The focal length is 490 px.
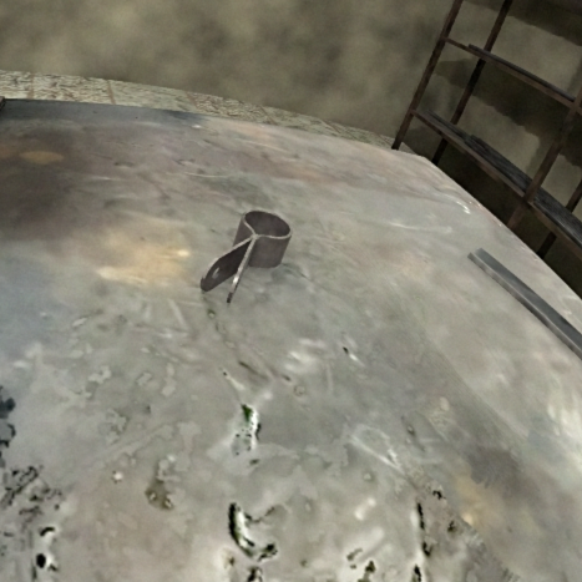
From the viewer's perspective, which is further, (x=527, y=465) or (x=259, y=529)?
(x=527, y=465)

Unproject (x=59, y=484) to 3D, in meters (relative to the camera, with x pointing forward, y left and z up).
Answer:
(0.169, 0.090, -0.076)

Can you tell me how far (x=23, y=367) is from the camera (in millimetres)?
205

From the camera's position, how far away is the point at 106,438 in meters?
0.194

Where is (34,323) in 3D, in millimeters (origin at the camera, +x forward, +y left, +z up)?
(228, 131, -16)

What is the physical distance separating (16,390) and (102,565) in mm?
90

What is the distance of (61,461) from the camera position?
17.7 cm

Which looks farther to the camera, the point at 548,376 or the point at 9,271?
the point at 548,376

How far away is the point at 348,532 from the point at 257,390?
86 millimetres

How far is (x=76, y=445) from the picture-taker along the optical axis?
0.608 feet

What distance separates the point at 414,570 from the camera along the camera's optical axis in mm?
192

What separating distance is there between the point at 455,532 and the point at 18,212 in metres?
0.328

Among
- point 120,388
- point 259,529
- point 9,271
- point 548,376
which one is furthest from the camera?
point 548,376

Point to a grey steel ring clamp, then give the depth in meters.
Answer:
(256, 227), 0.356 meters

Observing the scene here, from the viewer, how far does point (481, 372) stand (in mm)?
333

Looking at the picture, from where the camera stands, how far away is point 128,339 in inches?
9.60

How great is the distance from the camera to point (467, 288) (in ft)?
1.411

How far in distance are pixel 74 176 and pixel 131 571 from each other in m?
0.303
